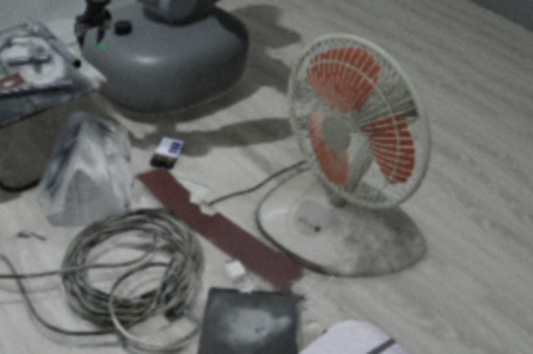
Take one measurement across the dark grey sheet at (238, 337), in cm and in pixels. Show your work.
Physical span ≈ 22.4 cm
Edge pixels: (201, 333), (299, 345)
Apparent span = sqrt((299 - 201)^2 + (345 - 333)^2) = 99 px
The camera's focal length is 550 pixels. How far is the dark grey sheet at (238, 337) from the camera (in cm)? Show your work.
Distance from the camera = focal length * physical span / apparent span = 550 * 22.4 / 99 = 124.4 cm
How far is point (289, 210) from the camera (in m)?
1.476
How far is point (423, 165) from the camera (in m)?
1.063
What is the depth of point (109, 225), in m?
1.392
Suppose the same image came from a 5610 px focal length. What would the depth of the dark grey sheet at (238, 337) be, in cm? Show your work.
Distance from the camera = focal length * physical span / apparent span = 5610 * 22.4 / 99 = 1269.3 cm
